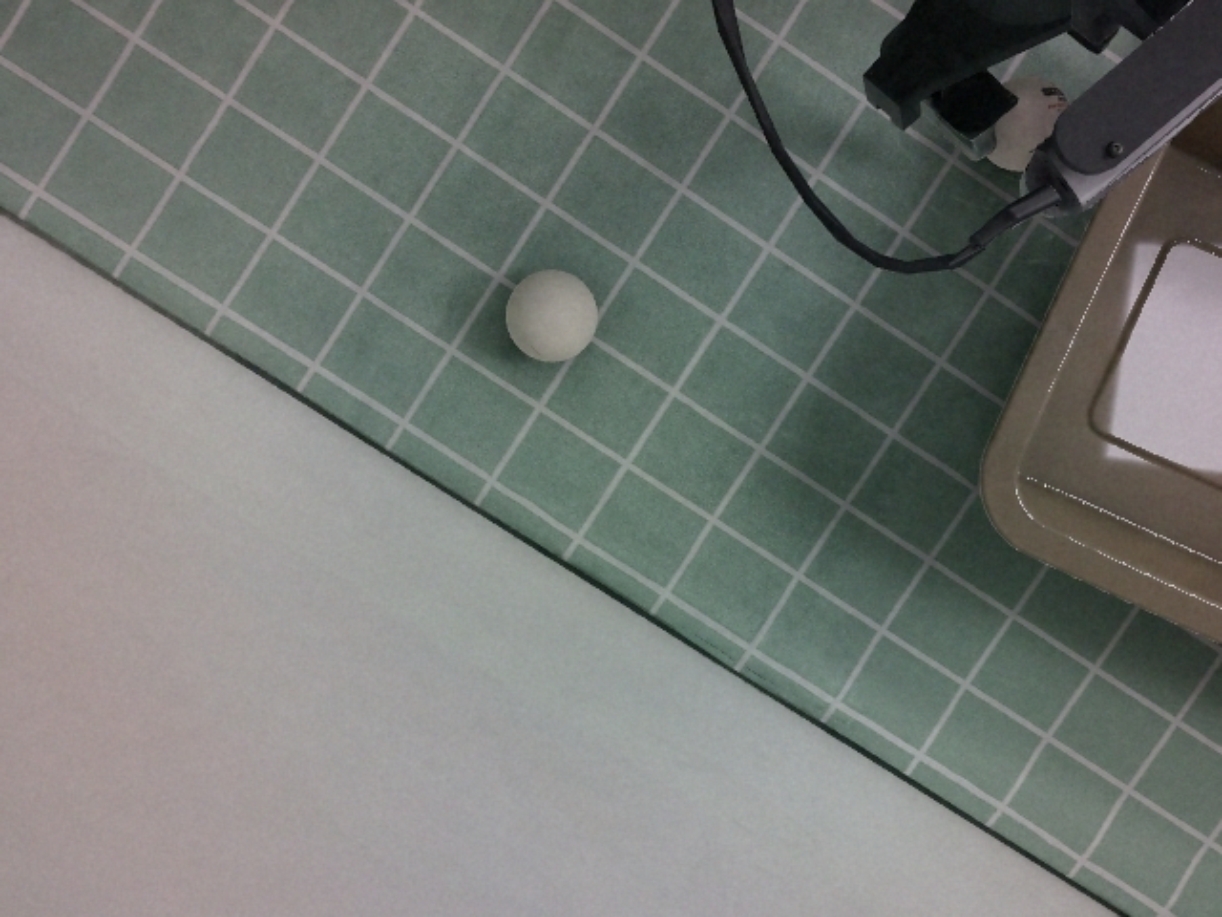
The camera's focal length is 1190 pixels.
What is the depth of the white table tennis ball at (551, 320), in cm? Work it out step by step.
True span: about 3.9 cm
Edges: (551, 269), (551, 361)
Span in pixels = 361 - 269 = 92 px
Depth = focal length * true span / span in pixels = 1190 * 3.9 / 92 = 50.4 cm
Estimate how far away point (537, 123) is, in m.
0.538
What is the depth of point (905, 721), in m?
0.561
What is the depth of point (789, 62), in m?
0.538
